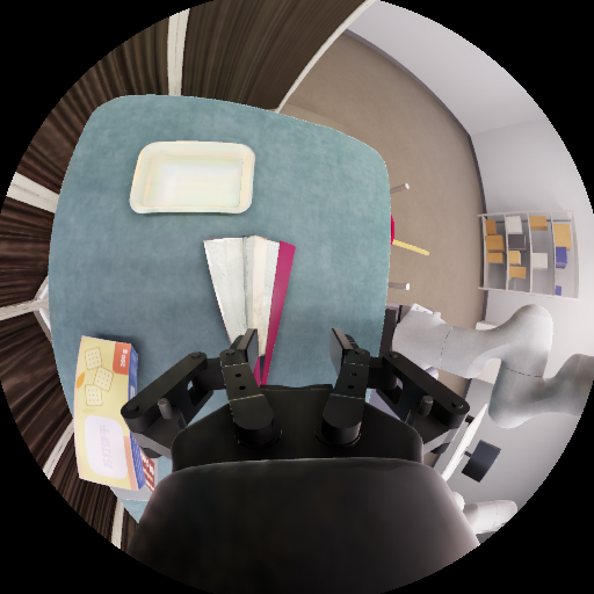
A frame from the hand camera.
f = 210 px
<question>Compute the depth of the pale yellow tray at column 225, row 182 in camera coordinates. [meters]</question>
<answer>0.299</answer>
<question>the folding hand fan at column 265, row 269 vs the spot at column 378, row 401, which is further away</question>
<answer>spot at column 378, row 401</answer>
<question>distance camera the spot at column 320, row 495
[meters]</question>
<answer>0.018</answer>
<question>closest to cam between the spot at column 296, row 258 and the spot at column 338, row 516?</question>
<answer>spot at column 338, row 516</answer>
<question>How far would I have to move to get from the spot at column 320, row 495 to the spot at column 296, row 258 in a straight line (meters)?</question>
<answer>0.362</answer>
